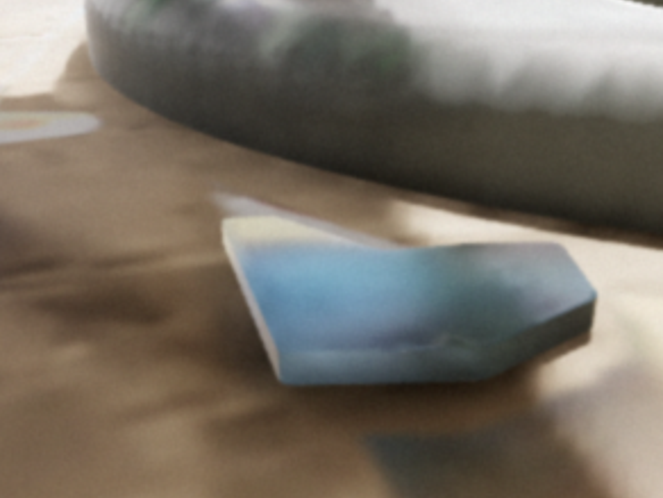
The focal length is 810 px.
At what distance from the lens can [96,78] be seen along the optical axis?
0.797 feet

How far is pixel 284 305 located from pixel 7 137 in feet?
0.379

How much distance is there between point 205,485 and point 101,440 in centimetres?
1.5

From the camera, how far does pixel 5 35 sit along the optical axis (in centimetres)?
30.5

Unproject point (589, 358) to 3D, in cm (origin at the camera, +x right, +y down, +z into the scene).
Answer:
(3.3, 1.4, 11.0)

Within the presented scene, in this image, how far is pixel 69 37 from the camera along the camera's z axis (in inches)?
11.77

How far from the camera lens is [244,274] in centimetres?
11.9

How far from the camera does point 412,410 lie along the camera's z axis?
99 mm

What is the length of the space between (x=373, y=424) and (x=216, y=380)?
2.1 centimetres

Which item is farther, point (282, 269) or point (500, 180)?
point (500, 180)

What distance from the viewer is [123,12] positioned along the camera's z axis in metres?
0.215

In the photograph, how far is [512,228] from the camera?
14.5cm

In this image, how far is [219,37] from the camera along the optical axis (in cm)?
18.1

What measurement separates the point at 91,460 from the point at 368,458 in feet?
0.102

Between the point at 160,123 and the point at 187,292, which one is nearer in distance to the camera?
the point at 187,292

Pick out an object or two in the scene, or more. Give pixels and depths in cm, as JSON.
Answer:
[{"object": "small blue angular chunk", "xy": [325, 299], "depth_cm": 11.1}]

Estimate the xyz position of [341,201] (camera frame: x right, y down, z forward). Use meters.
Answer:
(0.002, -0.009, 0.156)

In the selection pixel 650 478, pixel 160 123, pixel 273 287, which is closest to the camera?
pixel 650 478
